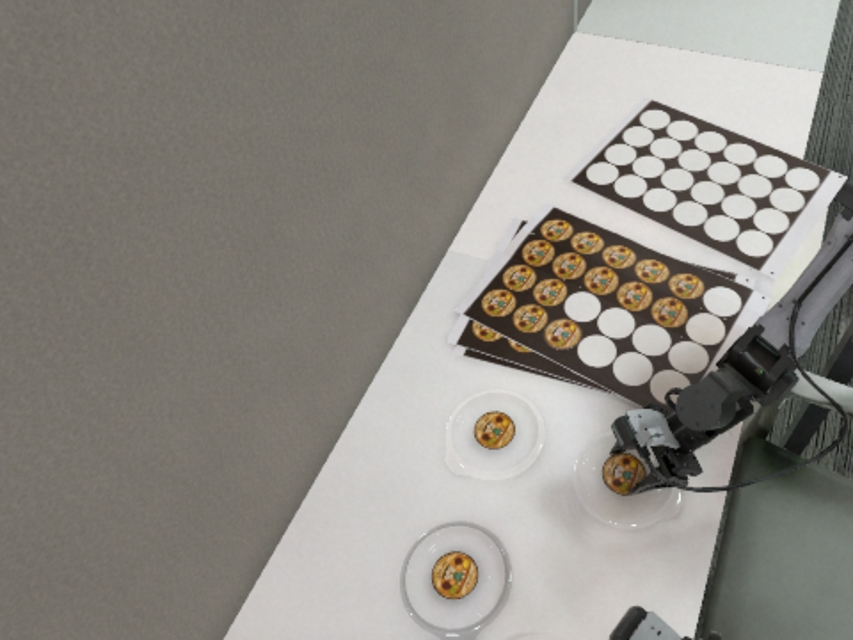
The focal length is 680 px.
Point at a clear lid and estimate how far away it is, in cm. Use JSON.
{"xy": [462, 424], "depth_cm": 106.0}
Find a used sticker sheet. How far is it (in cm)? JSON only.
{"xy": [731, 217], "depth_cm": 128.6}
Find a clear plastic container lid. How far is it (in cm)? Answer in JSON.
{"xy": [631, 509], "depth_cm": 96.6}
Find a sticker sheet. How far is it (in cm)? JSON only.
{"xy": [654, 297], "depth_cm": 118.0}
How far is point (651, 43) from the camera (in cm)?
163.2
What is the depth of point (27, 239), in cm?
50.2
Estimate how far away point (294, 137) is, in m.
0.762
